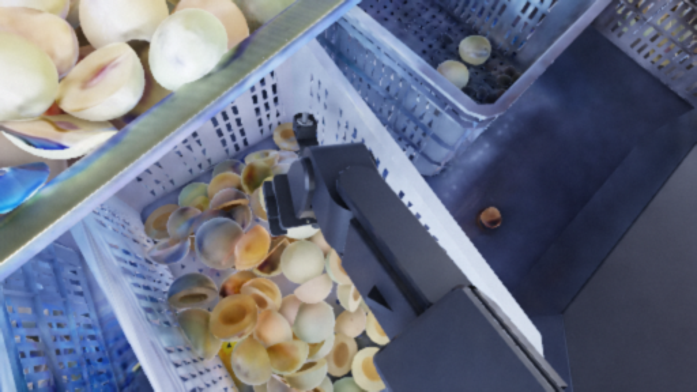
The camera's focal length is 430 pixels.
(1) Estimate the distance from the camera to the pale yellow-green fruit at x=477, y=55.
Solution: 86.4 centimetres.
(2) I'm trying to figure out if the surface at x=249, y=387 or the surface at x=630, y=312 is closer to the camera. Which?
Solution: The surface at x=630, y=312.
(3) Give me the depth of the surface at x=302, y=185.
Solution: 42.7 centimetres.
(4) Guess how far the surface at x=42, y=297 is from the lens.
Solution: 54.3 centimetres.
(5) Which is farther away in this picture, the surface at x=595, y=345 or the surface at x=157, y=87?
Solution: The surface at x=595, y=345.
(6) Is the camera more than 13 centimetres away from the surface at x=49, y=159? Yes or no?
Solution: Yes.
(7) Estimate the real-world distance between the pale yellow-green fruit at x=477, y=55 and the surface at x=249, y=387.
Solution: 73.2 centimetres.
